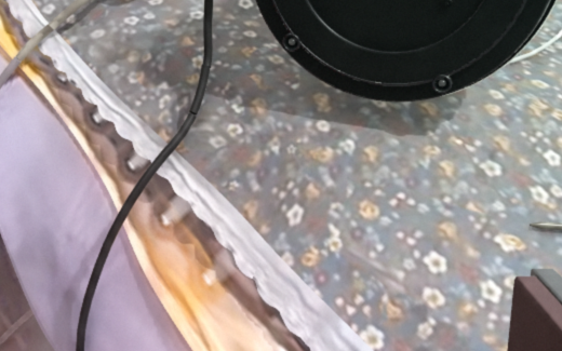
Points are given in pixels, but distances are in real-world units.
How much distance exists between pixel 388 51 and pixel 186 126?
0.146m

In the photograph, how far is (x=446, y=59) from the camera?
0.426 meters

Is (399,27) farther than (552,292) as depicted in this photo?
Yes

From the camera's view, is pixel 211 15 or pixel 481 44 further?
pixel 211 15

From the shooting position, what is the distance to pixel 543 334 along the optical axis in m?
0.098

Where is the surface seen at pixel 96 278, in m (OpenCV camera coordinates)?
(-0.129, 0.072, 0.482)

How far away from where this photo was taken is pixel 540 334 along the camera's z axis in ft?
0.324

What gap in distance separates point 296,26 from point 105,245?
0.197 m

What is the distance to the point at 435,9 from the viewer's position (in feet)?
1.372

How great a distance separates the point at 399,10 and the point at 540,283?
1.121 feet

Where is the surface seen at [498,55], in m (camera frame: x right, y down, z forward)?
(0.131, -0.072, 0.417)

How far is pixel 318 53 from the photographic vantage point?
0.450 meters

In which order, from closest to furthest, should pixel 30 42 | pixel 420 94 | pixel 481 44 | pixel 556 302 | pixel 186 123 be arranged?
pixel 556 302
pixel 481 44
pixel 420 94
pixel 186 123
pixel 30 42

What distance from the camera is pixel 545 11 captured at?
405 mm

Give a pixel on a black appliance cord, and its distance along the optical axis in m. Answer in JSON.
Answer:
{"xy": [111, 238], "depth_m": 0.473}

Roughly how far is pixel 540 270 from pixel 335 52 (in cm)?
35.0

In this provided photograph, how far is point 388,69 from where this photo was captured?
44.0cm

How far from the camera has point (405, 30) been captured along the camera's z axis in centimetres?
42.9
